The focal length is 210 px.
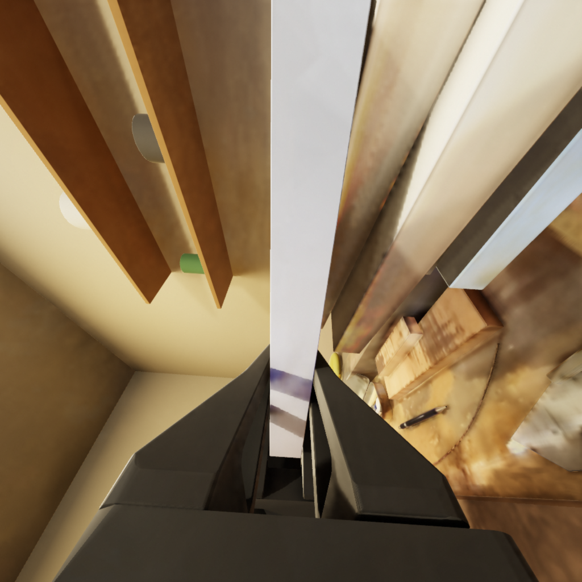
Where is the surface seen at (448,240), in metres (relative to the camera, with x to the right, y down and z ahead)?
(0.049, -0.016, 0.065)

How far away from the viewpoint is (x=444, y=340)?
254 millimetres

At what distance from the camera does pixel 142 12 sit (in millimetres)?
470

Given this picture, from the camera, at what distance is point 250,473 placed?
79 mm

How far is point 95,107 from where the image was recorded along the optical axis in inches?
28.92

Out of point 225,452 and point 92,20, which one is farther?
point 92,20

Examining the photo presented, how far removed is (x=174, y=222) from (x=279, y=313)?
1.18 metres

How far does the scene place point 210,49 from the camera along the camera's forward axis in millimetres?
620

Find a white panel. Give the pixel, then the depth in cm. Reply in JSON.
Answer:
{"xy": [300, 65], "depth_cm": 4.2}

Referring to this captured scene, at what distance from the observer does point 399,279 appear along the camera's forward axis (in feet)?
0.27

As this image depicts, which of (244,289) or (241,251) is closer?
(241,251)

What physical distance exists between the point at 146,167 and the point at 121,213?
22.3 cm

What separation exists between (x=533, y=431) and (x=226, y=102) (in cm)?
100.6

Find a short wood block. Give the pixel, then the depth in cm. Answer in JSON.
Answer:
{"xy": [410, 327], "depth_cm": 30.4}

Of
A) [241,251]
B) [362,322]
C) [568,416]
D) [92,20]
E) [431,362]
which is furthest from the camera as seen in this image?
[241,251]

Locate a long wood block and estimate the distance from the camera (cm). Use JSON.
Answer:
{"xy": [444, 322], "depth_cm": 25.6}

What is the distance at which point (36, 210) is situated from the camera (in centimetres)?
103.8

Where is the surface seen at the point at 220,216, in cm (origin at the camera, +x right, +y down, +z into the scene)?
(-33.6, -35.8, 100.6)

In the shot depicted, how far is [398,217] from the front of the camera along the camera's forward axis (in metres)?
0.06

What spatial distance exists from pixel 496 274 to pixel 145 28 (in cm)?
82.6
